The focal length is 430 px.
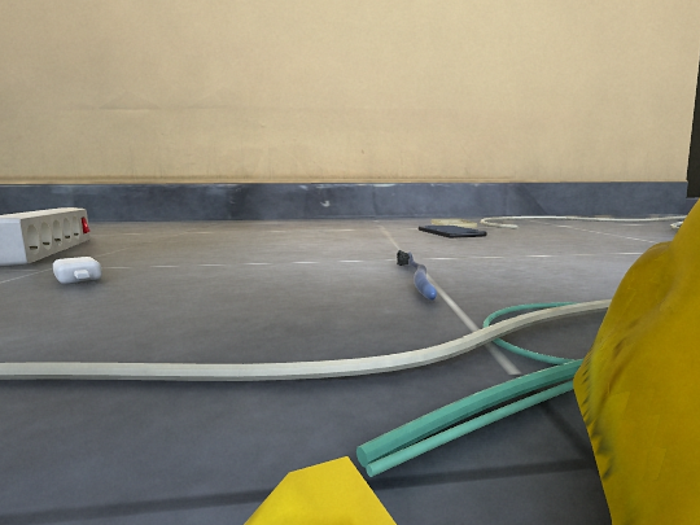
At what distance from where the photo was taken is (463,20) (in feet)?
3.892

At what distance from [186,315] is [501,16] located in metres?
1.257

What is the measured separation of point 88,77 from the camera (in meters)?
1.226

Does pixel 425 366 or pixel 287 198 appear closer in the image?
pixel 425 366

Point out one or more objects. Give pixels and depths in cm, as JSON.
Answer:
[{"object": "white power strip", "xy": [21, 244], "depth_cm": 54.3}, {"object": "off-white cord", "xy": [327, 370], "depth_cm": 19.4}]

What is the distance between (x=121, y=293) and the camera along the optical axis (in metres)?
0.392

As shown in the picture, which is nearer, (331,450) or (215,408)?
(331,450)

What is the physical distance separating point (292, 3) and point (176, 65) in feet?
1.130

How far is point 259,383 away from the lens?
200 mm

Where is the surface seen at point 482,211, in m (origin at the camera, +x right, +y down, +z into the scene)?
(0.405, -0.152, 1.265)

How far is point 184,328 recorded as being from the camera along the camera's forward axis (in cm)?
28.6

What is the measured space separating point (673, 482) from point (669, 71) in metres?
1.585

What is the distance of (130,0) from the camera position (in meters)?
1.193

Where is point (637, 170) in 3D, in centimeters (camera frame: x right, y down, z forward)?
(90.3, -29.0, 125.1)

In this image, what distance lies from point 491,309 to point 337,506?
11.49 inches

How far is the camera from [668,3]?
1171 millimetres

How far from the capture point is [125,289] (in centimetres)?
40.6

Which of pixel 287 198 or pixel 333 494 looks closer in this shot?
pixel 333 494
